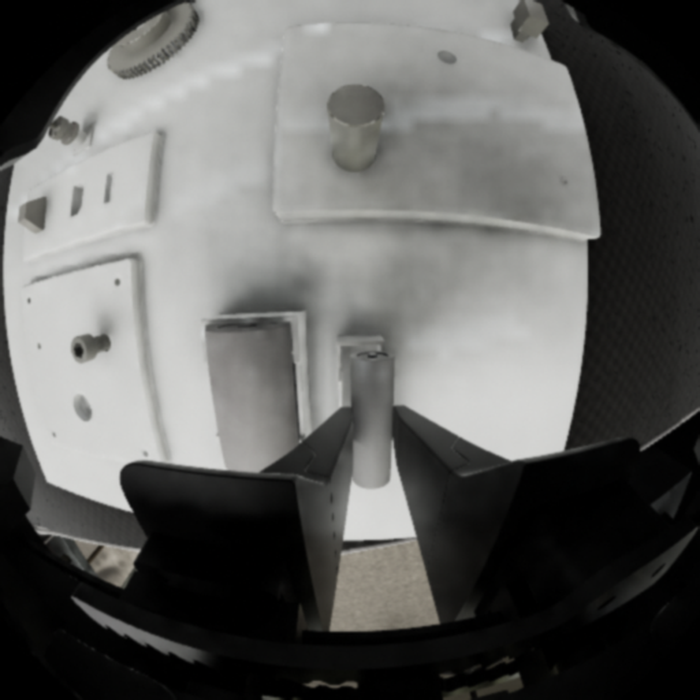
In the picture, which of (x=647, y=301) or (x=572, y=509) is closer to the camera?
(x=572, y=509)

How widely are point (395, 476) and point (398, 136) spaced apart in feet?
0.503

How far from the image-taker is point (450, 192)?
0.104 meters

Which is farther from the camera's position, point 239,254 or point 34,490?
point 34,490

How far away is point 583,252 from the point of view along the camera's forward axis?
120 millimetres

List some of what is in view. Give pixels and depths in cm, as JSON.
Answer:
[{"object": "grey cylinder peg", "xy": [361, 136], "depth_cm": 7.4}, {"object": "slim grey cylinder", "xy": [379, 429], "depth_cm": 10.2}, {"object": "small dark grey bolt", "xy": [82, 345], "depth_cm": 10.1}]

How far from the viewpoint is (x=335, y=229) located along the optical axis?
120mm

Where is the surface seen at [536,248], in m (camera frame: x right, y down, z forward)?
(0.088, -0.048, 0.121)

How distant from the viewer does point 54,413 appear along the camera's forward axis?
0.130m

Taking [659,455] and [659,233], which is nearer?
[659,233]

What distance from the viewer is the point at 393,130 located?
9.9cm

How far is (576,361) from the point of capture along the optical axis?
13.2cm

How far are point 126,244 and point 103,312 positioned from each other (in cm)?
3.6

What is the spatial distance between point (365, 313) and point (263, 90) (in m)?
0.120

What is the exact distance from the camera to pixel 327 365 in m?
0.132

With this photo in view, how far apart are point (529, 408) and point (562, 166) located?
4.73 inches

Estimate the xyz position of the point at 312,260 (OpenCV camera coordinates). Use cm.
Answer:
(-1.6, -3.7, 12.3)

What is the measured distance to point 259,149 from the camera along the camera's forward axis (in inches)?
4.42
